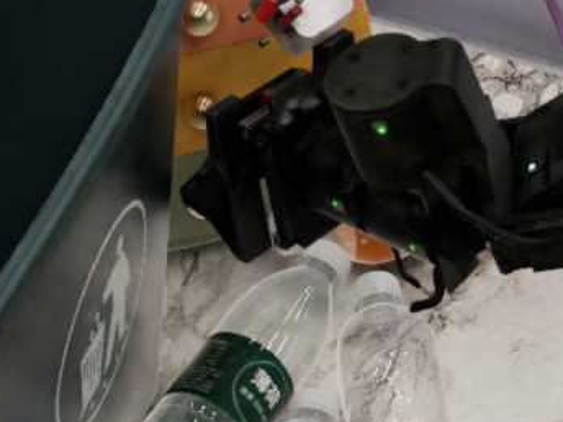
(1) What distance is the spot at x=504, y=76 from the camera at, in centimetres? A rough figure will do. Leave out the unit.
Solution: 169
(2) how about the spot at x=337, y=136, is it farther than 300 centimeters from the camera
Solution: Nope
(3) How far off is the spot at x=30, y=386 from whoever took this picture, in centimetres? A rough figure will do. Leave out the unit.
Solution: 117
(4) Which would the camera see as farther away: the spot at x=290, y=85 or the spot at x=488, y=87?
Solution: spot at x=488, y=87
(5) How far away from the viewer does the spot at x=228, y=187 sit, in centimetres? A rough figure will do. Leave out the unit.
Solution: 133
